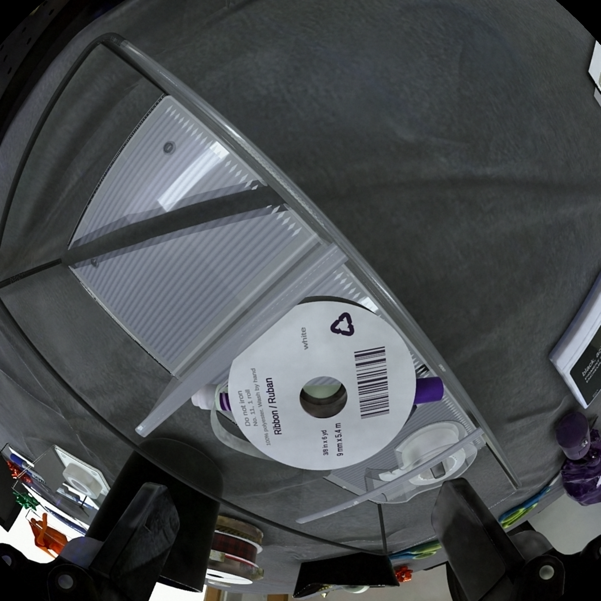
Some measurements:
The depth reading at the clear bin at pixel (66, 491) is 157 millimetres.
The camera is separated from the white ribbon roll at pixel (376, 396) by 108 millimetres.
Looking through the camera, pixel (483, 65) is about 79 millimetres away.
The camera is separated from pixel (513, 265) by 118 millimetres.
